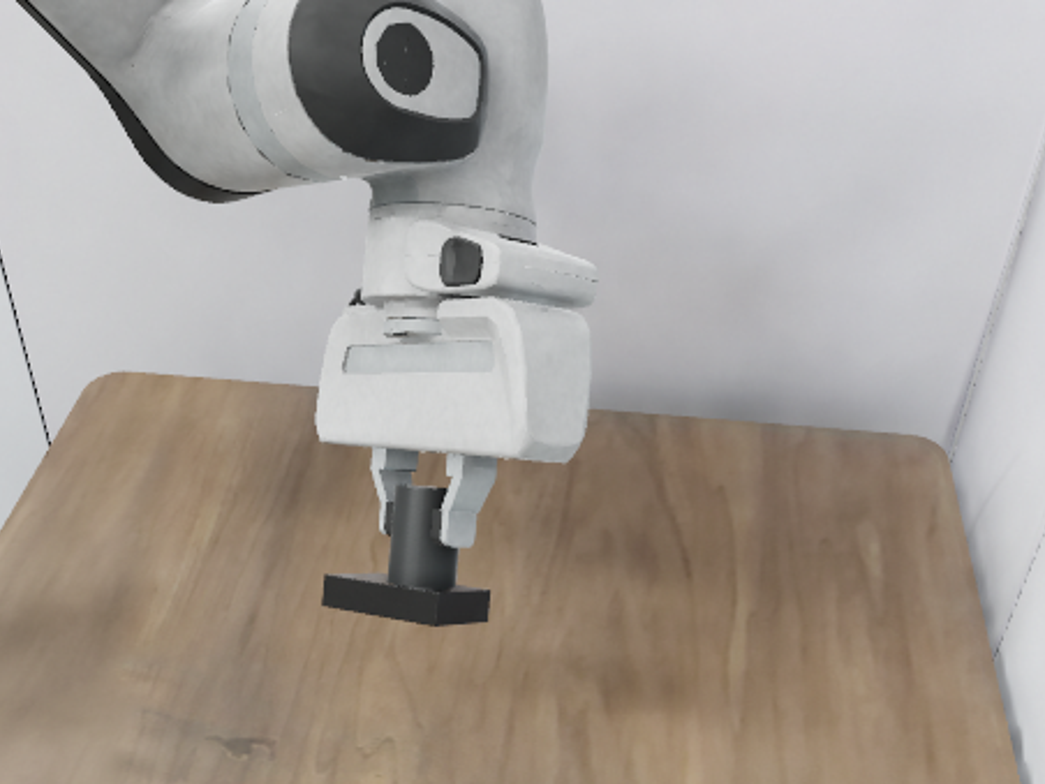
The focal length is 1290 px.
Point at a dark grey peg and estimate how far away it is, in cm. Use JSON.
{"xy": [428, 588], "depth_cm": 65.4}
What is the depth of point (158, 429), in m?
1.04
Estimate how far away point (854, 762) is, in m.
0.79
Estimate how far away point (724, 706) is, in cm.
82.4
